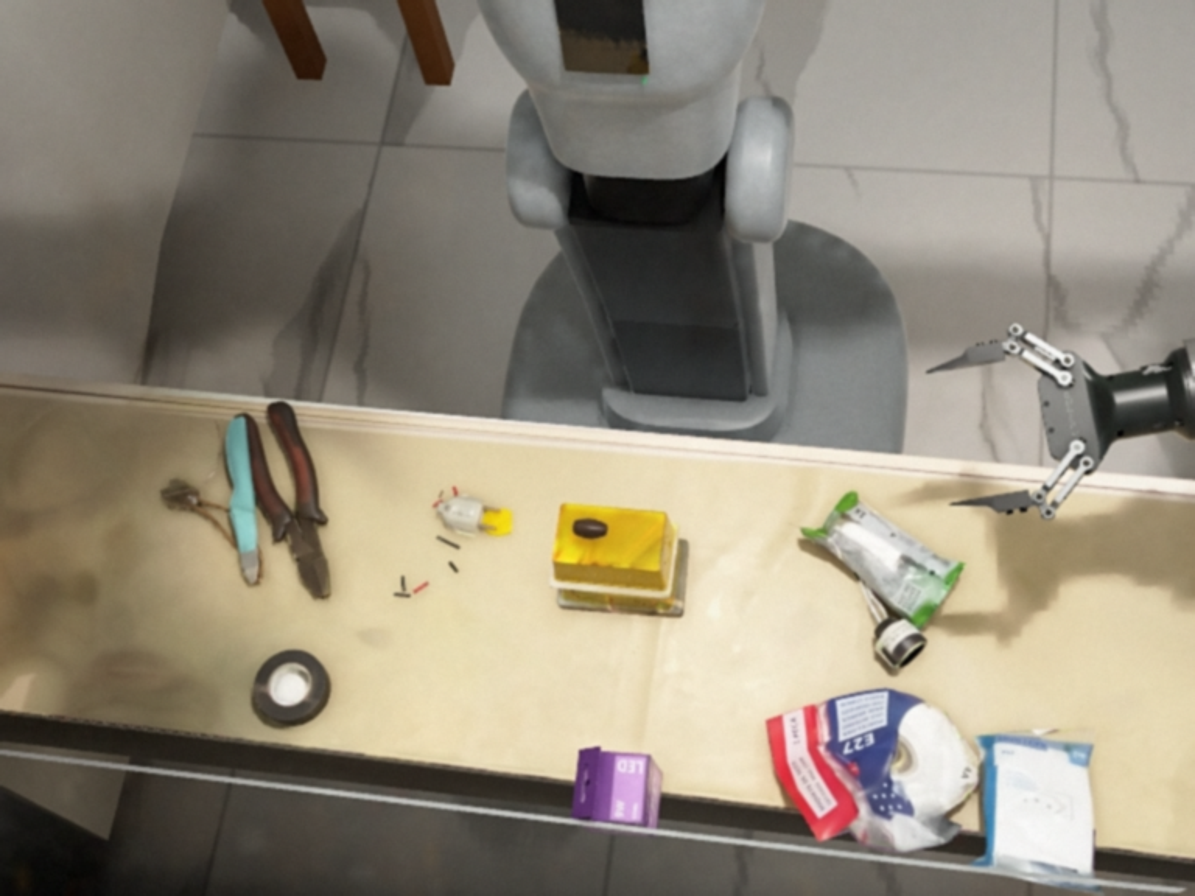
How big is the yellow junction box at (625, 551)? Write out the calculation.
Actual size ~ 10.9 cm
Opposite edges: (554, 544), (675, 556)
Apparent size = sqrt((675 - 554)**2 + (556 - 544)**2) = 122 px
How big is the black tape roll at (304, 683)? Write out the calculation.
Actual size ~ 7.0 cm
Opposite edges: (265, 661), (318, 714)
Apparent size = sqrt((318 - 265)**2 + (714 - 661)**2) = 75 px
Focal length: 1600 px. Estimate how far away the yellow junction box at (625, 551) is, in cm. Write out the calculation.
Depth = focal length * actual size / apparent size = 1600 * 10.9 / 122 = 143.0 cm
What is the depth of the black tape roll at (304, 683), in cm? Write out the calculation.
Depth = focal length * actual size / apparent size = 1600 * 7.0 / 75 = 149.3 cm
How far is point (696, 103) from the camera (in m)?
1.359
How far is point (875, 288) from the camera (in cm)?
223.4
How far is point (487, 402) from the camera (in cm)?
252.1
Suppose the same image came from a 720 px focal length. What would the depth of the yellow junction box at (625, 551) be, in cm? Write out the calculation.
Depth = focal length * actual size / apparent size = 720 * 10.9 / 122 = 64.3 cm
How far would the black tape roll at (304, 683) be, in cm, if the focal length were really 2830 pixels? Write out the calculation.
Depth = focal length * actual size / apparent size = 2830 * 7.0 / 75 = 264.1 cm
